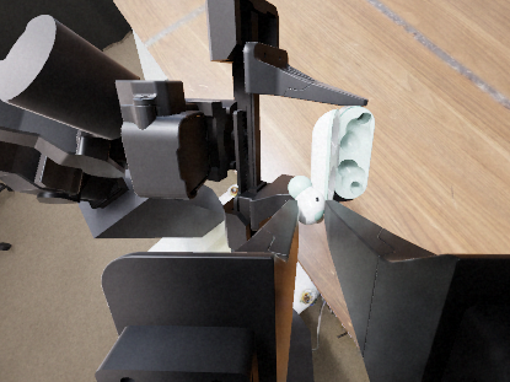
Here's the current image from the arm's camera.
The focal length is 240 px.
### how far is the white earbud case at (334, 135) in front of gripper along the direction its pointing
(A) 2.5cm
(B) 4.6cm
(B)

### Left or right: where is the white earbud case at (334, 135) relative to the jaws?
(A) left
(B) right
(B)

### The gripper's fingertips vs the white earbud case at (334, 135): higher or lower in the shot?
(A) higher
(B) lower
(B)

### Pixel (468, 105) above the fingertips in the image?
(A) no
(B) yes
(B)

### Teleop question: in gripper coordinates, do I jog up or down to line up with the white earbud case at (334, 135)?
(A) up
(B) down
(A)

